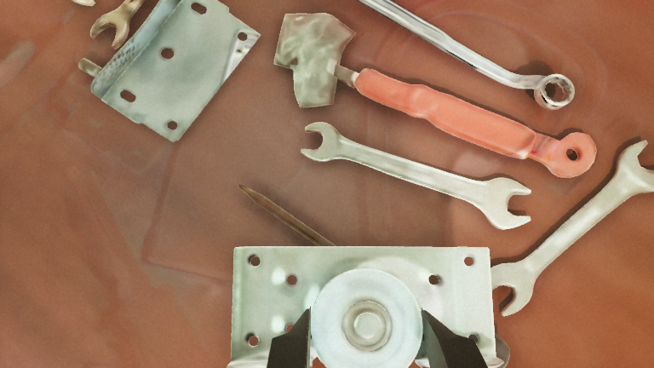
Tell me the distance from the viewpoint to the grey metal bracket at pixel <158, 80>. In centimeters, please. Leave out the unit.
26.8
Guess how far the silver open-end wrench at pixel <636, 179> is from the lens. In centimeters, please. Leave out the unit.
25.5
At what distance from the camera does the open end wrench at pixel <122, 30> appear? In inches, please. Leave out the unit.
10.6
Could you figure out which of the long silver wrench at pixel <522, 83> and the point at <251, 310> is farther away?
long silver wrench at pixel <522, 83>
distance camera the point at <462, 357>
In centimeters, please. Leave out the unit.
15.3
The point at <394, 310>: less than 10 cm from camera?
no
